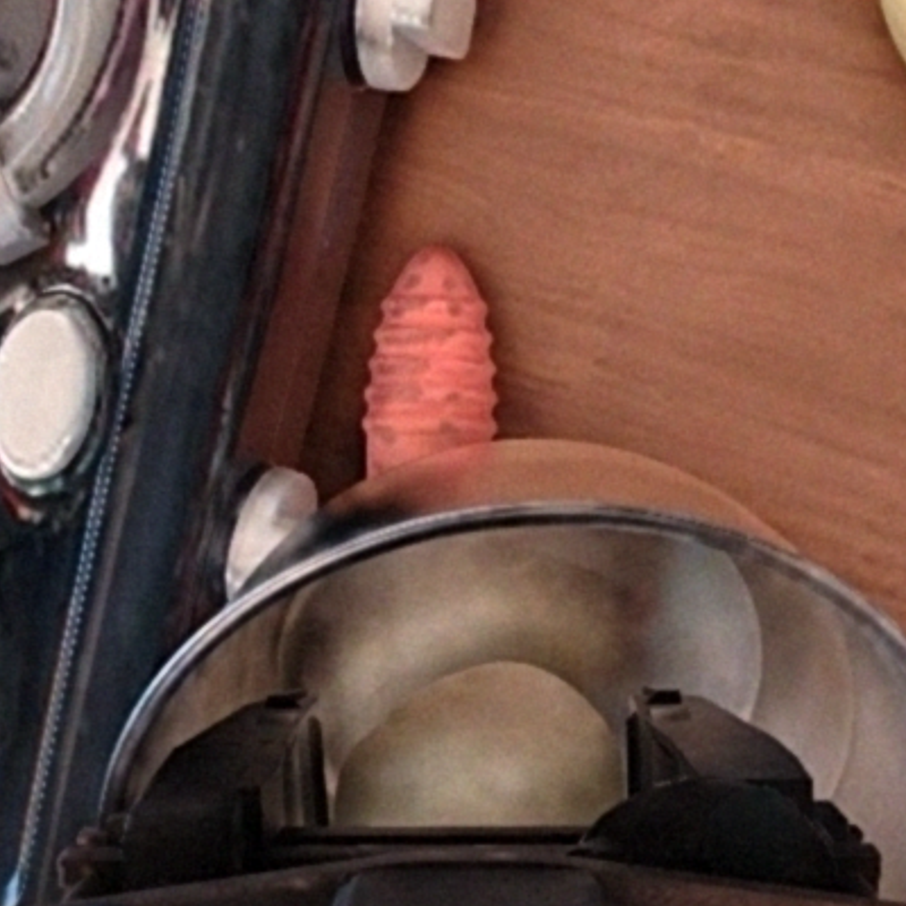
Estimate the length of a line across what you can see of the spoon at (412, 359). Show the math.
Real size ≈ 2.1 cm
Opposite edges: (369, 363), (488, 354)
Size in the image = √((488 - 369)² + (363 - 354)²) = 119 px
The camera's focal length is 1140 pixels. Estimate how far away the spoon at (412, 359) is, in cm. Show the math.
Distance from the camera = focal length × real size / size in the image = 1140 × 2.1 / 119 = 20.1 cm
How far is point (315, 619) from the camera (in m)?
0.189
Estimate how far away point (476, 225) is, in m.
0.205
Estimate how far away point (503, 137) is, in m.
0.202
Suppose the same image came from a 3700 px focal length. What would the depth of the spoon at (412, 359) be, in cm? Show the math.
Distance from the camera = focal length × real size / size in the image = 3700 × 2.1 / 119 = 65.3 cm
